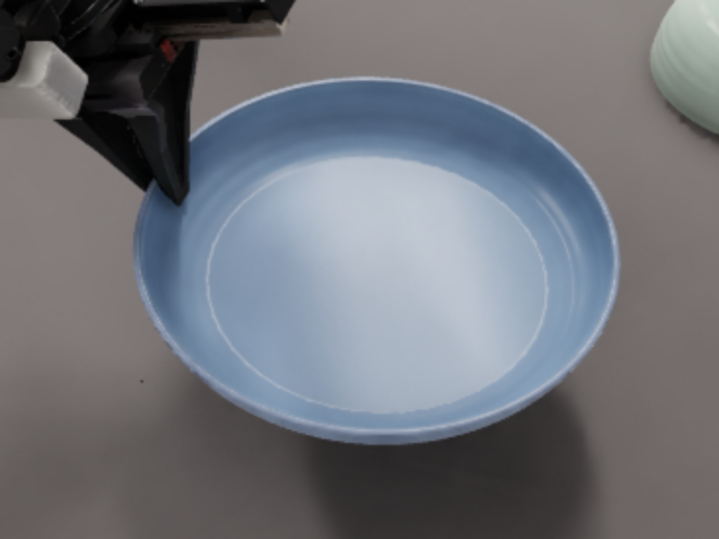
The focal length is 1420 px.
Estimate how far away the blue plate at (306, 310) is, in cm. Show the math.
Real size ≈ 19.9 cm
Edge pixels: (133, 260), (619, 260)
Apparent size = 619 − 133 = 486 px
Distance = focal length × real size ÷ apparent size = 1420 × 19.9 ÷ 486 = 58.1 cm
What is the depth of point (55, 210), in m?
0.692
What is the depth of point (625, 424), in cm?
63.8
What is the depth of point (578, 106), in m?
0.780
